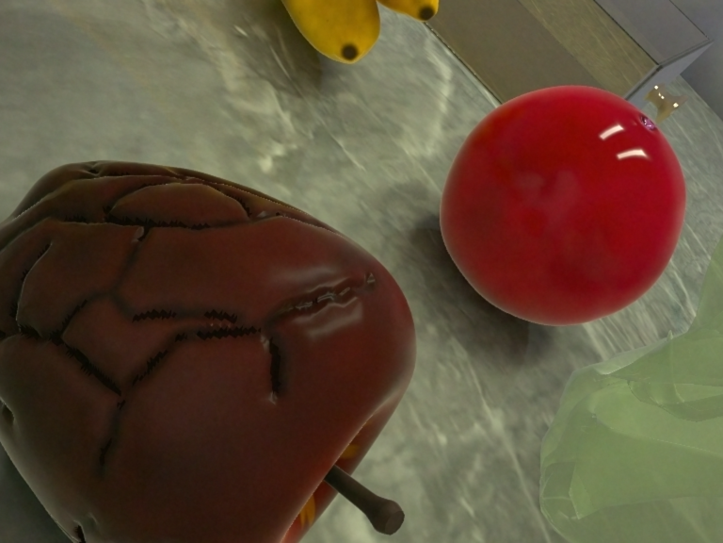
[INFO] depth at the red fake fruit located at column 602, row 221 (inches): 9
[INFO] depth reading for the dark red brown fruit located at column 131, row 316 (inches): 4
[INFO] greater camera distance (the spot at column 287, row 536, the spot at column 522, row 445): spot at column 522, row 445
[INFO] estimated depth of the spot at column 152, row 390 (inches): 4
